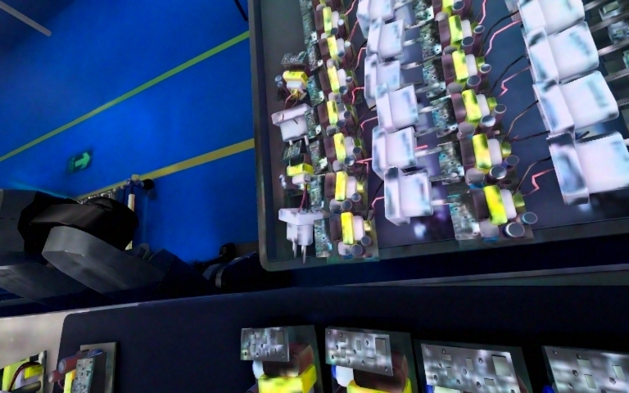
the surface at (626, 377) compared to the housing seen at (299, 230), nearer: The surface at (626, 377)
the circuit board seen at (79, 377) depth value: 17 centimeters
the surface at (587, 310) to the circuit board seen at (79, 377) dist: 31 centimeters
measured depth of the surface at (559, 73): 16 centimeters
